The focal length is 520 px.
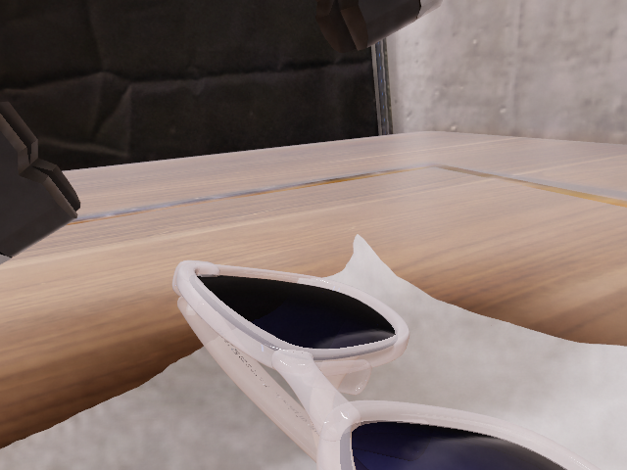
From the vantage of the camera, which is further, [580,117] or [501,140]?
[501,140]

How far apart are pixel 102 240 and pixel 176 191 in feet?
0.44

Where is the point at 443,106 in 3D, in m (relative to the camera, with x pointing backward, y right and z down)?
(-0.757, 0.191, -0.189)

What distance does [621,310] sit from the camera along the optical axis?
0.547ft

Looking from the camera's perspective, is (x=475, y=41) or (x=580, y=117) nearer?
(x=580, y=117)

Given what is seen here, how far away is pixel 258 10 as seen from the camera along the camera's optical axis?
2.193ft

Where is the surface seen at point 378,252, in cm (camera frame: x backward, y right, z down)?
(-23.8, 3.0, 0.8)

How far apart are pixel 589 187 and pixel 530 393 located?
0.27 metres

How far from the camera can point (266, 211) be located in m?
0.33

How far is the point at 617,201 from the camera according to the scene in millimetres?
306

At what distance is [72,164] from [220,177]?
8.71 inches

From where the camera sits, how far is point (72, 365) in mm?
152

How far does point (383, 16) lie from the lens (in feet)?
0.25

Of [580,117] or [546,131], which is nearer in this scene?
[580,117]

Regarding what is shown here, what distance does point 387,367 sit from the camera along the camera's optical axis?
0.14 m

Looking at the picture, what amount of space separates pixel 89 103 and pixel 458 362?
0.56 m

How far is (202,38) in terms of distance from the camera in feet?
2.09

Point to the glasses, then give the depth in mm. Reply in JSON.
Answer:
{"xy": [249, 317], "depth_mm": 100}
